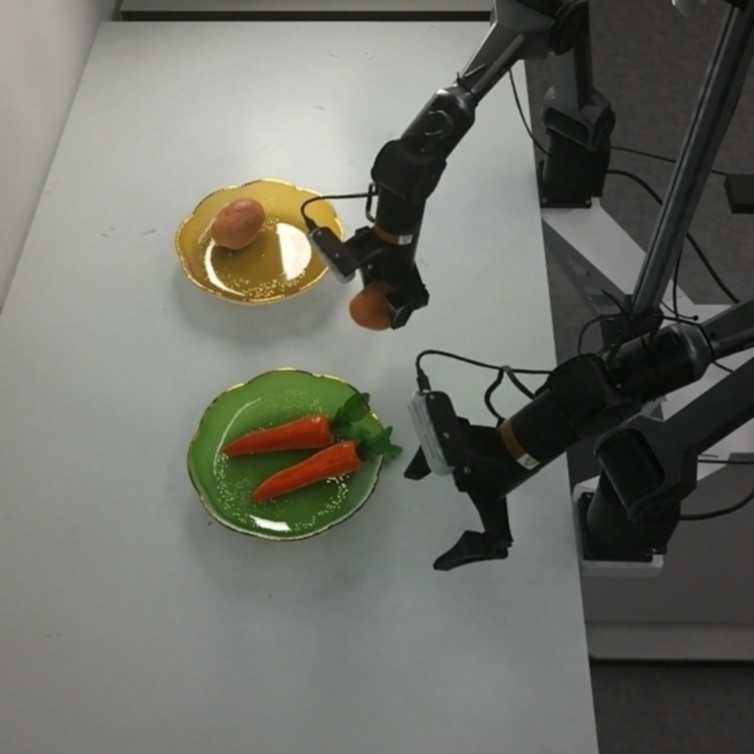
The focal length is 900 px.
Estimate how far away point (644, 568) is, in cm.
108.7
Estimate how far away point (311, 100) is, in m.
1.582
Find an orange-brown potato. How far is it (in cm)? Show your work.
Location: (239, 217)
Edges: (217, 244), (260, 202)
Size in pixels = √((260 - 217)² + (244 - 202)²) = 60 px
True size ≈ 9.2 cm
Depth = focal length × true size / size in pixels = 900 × 9.2 / 60 = 138.0 cm
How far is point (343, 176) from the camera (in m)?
1.470
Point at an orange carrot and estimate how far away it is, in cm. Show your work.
Location: (299, 475)
Edges: (257, 489), (390, 443)
Size in pixels = √((390 - 257)² + (489 - 443)²) = 141 px
True size ≈ 17.5 cm
Depth = focal length × true size / size in pixels = 900 × 17.5 / 141 = 111.7 cm
